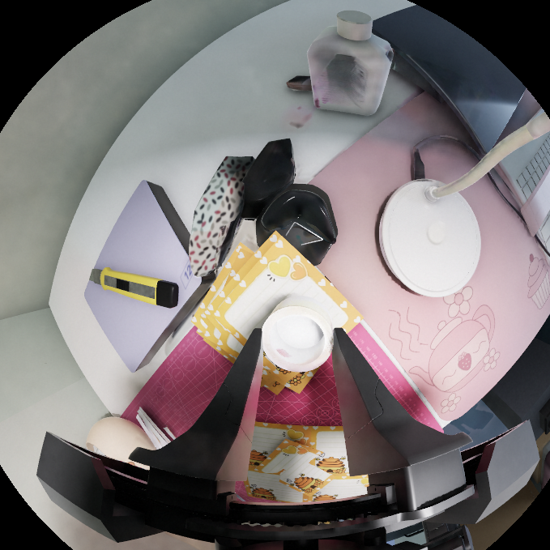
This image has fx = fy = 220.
I need the width of the tape roll. Use mm. Don't use digits. thirty-three millimetres
Identify whichever of the tape roll and the black cable at (x=419, y=166) lies farther from the camera. the black cable
